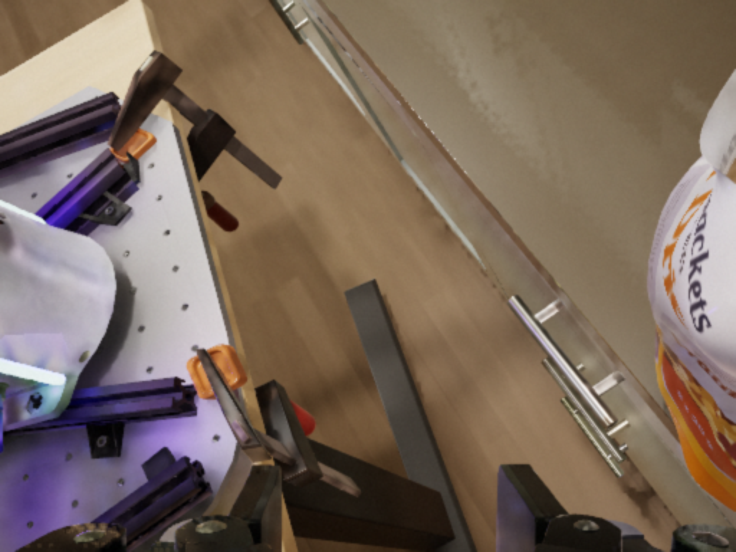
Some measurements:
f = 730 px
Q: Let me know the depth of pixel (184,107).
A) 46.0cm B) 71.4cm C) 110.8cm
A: B
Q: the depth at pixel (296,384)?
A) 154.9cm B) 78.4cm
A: A
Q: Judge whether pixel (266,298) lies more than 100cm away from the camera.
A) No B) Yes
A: B
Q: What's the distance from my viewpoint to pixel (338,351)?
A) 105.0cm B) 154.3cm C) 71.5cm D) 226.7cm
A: B
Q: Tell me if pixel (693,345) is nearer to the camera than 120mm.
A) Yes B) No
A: B
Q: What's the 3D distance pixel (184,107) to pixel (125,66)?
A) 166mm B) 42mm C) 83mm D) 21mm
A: C
